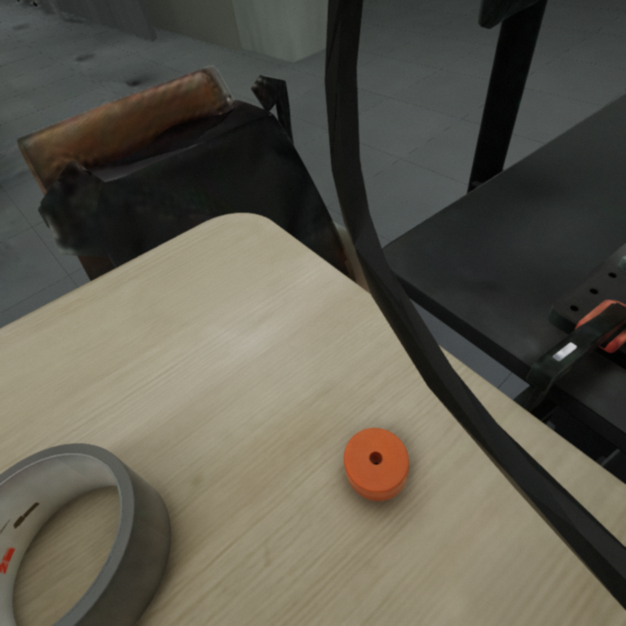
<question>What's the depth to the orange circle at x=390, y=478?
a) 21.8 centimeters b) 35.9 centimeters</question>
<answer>a) 21.8 centimeters</answer>
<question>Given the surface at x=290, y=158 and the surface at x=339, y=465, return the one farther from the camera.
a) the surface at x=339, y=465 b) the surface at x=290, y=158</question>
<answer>b) the surface at x=290, y=158</answer>
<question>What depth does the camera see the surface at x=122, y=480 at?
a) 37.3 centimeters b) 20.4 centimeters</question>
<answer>b) 20.4 centimeters</answer>
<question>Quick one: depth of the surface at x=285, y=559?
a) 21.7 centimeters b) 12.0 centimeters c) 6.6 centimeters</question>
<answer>a) 21.7 centimeters</answer>
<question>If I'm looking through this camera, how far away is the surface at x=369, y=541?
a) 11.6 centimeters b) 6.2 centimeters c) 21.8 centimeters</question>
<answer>c) 21.8 centimeters</answer>
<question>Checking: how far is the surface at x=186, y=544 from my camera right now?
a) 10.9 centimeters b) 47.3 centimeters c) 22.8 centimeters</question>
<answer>c) 22.8 centimeters</answer>
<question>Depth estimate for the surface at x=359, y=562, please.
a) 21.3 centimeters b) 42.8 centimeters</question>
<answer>a) 21.3 centimeters</answer>
